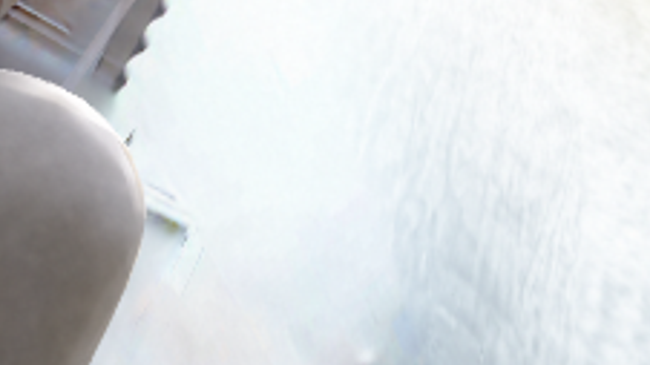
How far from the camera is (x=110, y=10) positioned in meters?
2.245

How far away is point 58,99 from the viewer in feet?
0.972

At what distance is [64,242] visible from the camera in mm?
274

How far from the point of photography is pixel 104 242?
0.923 feet

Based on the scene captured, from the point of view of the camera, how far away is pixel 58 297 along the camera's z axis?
271 millimetres

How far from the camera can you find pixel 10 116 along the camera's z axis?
28.3 centimetres

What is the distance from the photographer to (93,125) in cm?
29.7

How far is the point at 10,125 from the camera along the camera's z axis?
0.282 meters
